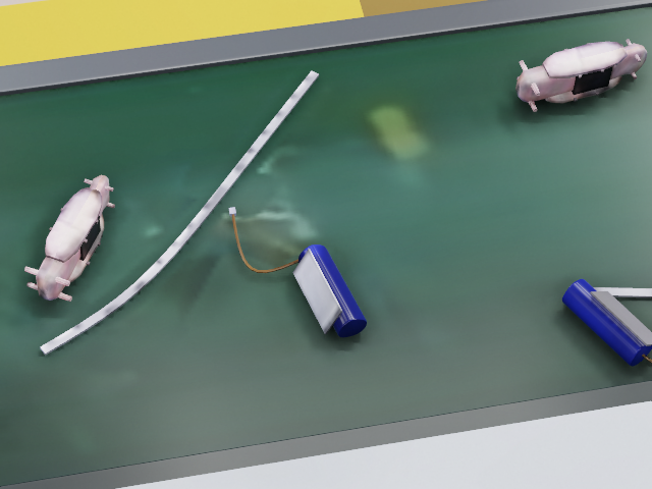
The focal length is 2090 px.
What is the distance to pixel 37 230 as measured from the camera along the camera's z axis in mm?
1376

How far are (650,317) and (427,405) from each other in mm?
162

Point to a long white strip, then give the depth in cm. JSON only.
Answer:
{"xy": [277, 118], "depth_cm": 143.0}

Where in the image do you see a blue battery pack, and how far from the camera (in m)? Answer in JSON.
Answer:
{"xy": [314, 266], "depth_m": 1.337}

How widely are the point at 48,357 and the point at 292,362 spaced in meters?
0.154

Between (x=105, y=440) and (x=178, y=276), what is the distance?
0.129 m

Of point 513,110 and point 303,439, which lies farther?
point 513,110

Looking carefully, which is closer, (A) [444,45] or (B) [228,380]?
(B) [228,380]

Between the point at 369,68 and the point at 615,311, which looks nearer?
the point at 615,311

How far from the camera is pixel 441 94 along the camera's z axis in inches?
57.14

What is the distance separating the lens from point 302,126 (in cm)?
143.1

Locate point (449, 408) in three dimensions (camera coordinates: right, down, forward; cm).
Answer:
(7.7, 10.2, 130.7)

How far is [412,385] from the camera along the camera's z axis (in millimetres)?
1315

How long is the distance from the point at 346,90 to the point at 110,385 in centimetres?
28.4

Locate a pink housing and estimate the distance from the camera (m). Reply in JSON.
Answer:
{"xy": [65, 235], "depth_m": 1.332}

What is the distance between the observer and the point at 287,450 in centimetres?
128.1

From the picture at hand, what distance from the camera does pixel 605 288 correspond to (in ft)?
4.454

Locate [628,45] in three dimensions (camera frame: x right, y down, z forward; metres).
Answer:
(0.214, -0.141, 1.482)

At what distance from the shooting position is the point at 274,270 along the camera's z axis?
1.355m

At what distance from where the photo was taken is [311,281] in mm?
1340
